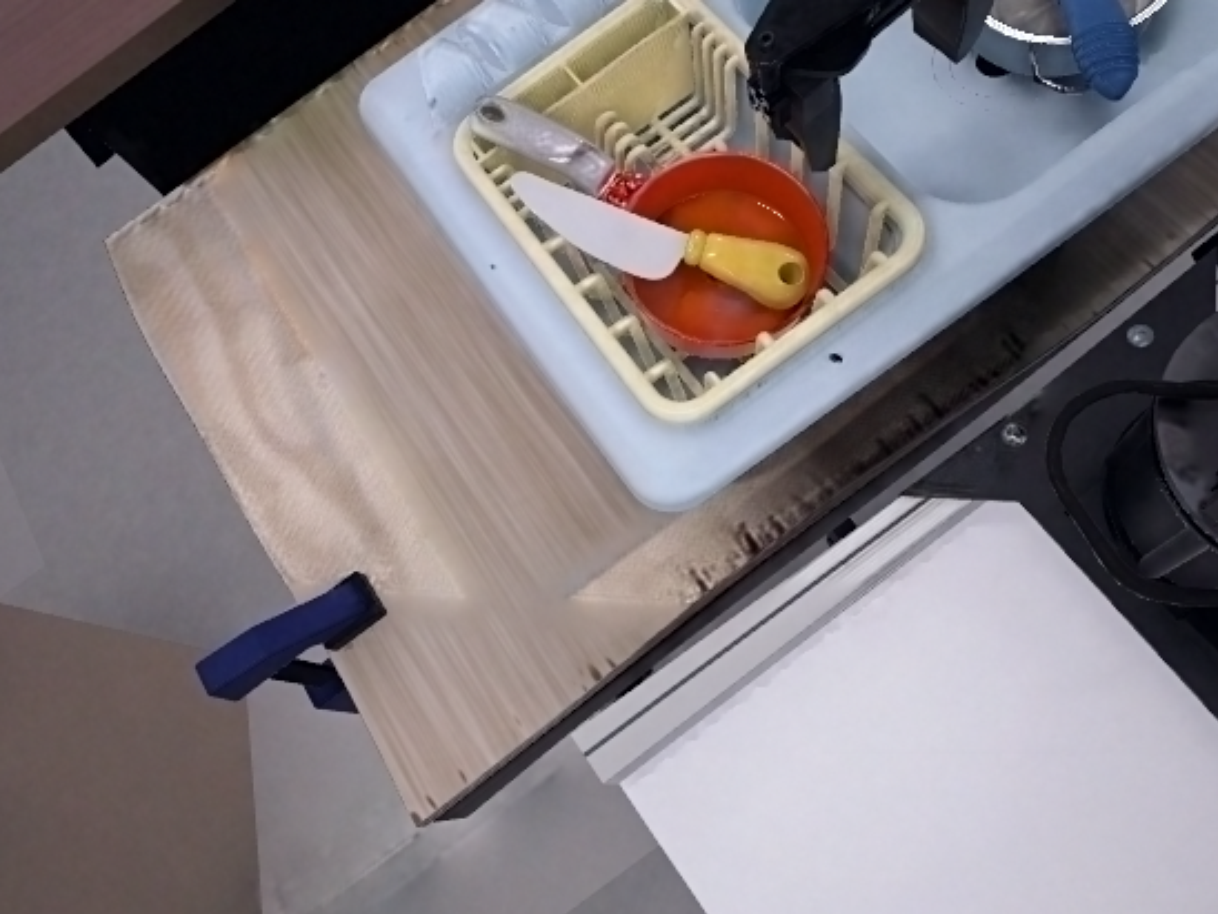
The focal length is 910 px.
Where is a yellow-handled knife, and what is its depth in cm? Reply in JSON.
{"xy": [712, 252], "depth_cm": 38.9}
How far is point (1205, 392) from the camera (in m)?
0.277
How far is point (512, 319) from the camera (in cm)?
38.7
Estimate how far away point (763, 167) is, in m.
0.398
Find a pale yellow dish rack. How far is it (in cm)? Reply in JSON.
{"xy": [881, 187], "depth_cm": 36.2}
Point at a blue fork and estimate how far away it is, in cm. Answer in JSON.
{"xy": [1090, 27], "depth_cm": 38.5}
